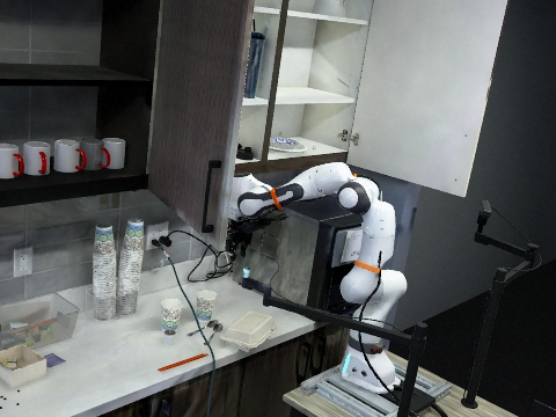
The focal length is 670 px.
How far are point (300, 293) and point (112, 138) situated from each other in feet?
3.524

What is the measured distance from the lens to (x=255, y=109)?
2747mm

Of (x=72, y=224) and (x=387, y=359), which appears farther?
(x=72, y=224)

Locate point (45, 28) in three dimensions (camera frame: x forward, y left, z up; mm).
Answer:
(2261, 793, 615)

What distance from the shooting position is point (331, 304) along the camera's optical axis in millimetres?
3030

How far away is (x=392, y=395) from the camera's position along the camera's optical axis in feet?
7.374

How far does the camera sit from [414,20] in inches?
113.70

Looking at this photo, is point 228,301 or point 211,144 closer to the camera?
point 211,144

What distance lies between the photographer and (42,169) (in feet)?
6.960

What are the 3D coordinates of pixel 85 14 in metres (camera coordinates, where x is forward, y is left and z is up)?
(2.354, 0.684, 0.689)

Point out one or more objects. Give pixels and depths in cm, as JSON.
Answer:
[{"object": "beige takeout container", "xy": [255, 323], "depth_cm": 262.7}, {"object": "cupboard door", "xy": [203, 66], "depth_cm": 192.4}]

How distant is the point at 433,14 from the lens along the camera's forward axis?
9.285ft

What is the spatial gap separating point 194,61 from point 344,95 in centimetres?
132.8

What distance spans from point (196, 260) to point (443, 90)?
1.335 metres

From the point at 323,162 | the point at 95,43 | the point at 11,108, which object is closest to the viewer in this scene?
the point at 11,108

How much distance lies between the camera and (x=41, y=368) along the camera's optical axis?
220.9cm

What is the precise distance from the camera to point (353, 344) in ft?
7.773

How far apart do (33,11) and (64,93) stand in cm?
30.3
